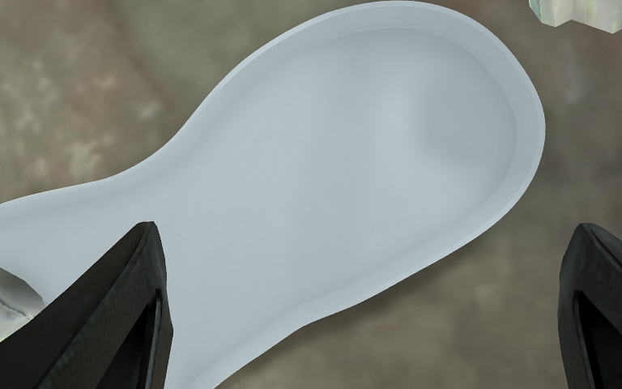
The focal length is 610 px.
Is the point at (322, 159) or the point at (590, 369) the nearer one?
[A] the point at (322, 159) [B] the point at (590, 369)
B
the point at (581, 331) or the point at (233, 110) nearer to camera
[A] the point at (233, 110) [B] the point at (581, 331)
B
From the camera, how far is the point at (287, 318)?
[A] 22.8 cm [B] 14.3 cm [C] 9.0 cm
A
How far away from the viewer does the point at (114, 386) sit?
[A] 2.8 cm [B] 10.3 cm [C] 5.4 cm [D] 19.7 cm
B
